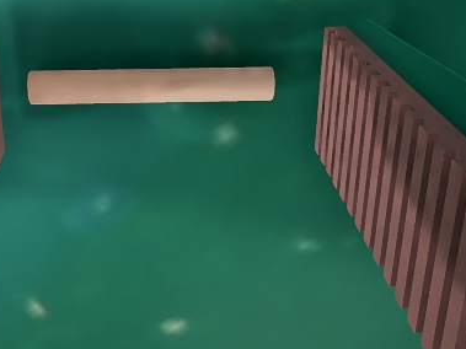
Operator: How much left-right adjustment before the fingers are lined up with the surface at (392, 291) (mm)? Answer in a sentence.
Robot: Measured sideways from the fingers, the position of the surface at (392, 291) is 43 mm right.
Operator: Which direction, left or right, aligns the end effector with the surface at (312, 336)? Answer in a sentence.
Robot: The lateral correction needed for the surface at (312, 336) is to the right.
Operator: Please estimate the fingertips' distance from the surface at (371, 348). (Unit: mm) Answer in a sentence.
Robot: The distance separating the surface at (371, 348) from the fingertips is 68 mm.
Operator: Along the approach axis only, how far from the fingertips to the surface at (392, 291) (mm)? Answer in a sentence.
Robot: Looking down the gripper's axis, the fingertips are behind the surface at (392, 291) by 5 mm.
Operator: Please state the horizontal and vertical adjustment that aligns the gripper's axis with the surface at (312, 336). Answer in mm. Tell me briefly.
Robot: You'd move 29 mm right and 51 mm down.
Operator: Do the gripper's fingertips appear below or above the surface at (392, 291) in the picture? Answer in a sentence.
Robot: In the picture, the gripper's fingertips are above the surface at (392, 291).
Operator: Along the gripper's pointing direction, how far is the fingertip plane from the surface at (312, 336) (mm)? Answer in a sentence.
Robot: To be level with the surface at (312, 336), the gripper must still advance 5 mm.
